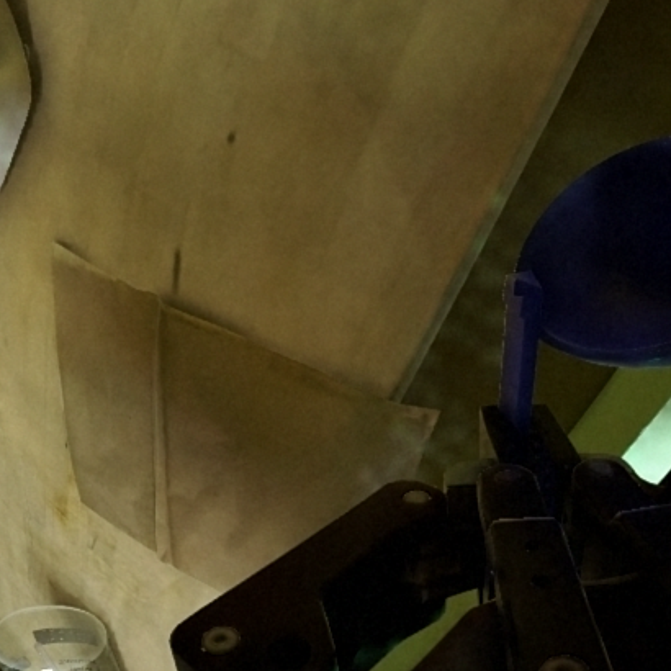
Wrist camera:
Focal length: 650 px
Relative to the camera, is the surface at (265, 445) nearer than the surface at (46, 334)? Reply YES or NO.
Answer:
YES
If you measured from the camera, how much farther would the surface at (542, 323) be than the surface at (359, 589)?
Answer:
Approximately 0.046 meters.
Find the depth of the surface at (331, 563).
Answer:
0.097 meters or so.
